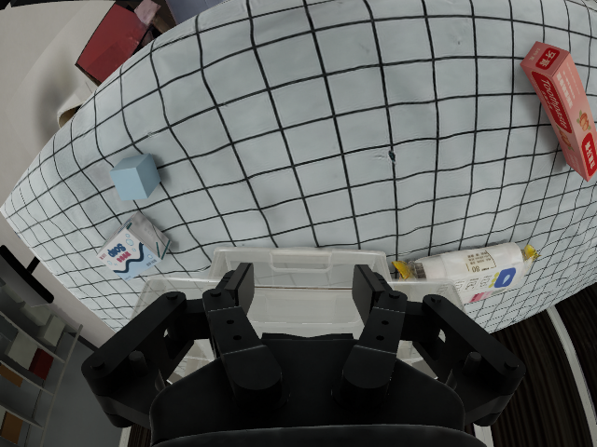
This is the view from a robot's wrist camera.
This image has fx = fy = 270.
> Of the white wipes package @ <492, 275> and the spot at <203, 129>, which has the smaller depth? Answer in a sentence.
I'd say the spot at <203, 129>.
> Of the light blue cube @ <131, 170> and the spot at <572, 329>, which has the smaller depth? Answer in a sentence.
I'd say the light blue cube @ <131, 170>.
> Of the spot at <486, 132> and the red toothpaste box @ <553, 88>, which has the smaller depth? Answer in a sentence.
I'd say the red toothpaste box @ <553, 88>.
